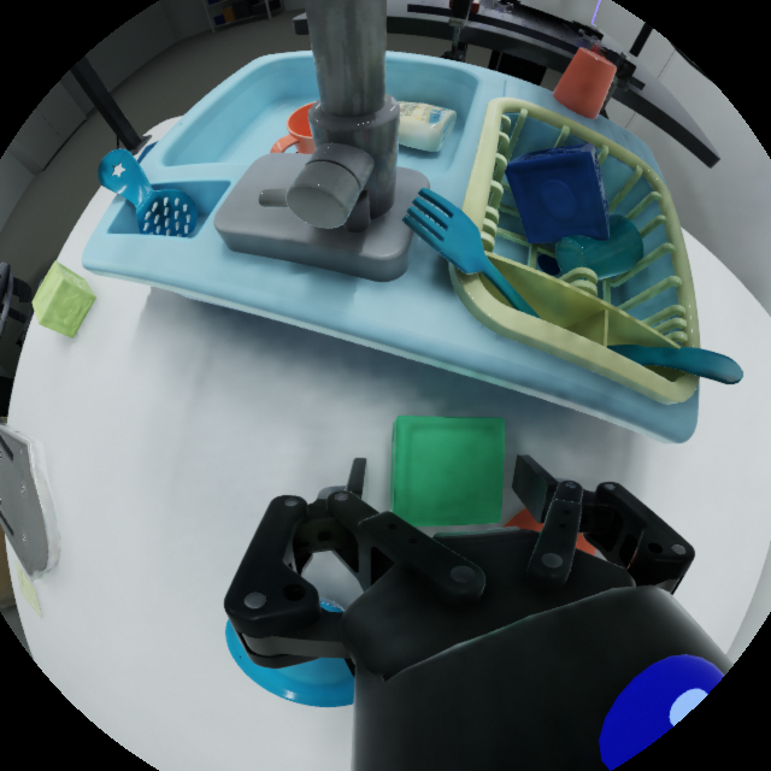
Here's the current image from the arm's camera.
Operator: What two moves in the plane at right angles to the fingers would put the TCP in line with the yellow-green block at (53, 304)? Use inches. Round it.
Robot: Left: 14 in, then up: 5 in.
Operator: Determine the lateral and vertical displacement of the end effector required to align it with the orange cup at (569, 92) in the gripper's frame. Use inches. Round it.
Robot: Right: 4 in, then up: 10 in.
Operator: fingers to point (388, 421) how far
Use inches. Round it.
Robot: 2 in.
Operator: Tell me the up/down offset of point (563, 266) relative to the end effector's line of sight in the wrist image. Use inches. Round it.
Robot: Up: 5 in.
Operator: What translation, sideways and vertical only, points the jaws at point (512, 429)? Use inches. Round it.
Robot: Right: 2 in, then up: 0 in.
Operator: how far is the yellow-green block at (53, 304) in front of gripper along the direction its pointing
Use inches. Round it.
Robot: 1 in.
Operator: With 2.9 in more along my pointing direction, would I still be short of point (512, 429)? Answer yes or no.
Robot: No.
